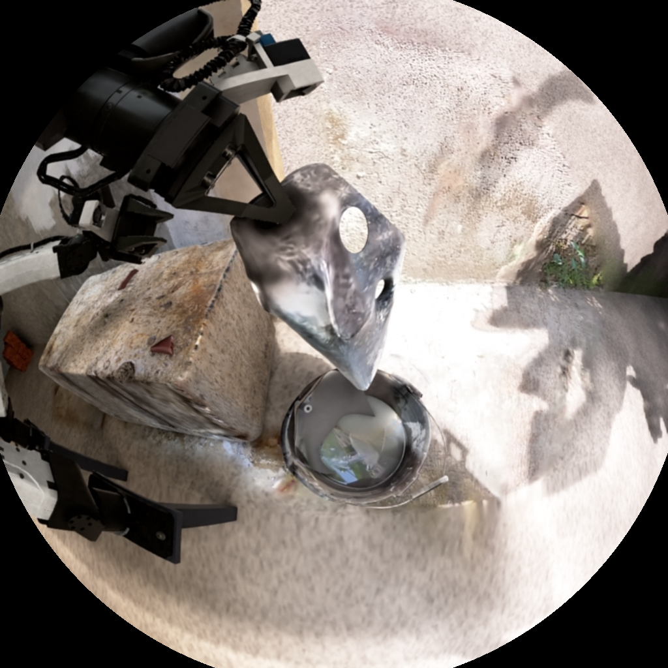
What is the depth value of the large speckled block at (122, 367) (mm)?
Answer: 352 millimetres.
Is the point at (102, 275) farther from the camera than the point at (193, 352), or is it the other way around?
Answer: The point at (102, 275).
Depth of the point at (63, 273) from the viewer (mm)?
Answer: 213 millimetres.
Compare the depth of the point at (279, 589) and the point at (333, 269). Which is farther?
Answer: The point at (279, 589).
Roughly how far is the point at (333, 269) from the bucket at (382, 440) in the actual scene (mm)?
Answer: 458 millimetres.
I'm trying to figure out if the point at (299, 452) or the point at (561, 381) is closer to the camera. Which?
Answer: The point at (299, 452).
I want to know how far the bucket at (382, 440) is from the camera. In mm, please.
Answer: 522 millimetres.
Not the pixel distance, the real one: how far is the large speckled block at (122, 367) from the point at (561, 381) (mm)?
Answer: 1361 millimetres.
